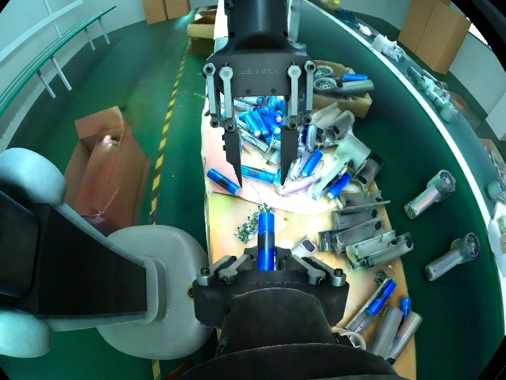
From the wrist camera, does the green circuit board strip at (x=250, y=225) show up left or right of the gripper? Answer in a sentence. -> I'd say left.
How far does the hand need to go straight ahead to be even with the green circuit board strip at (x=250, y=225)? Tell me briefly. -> Estimated 110mm.
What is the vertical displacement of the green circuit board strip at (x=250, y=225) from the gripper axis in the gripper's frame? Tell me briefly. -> 5mm up.
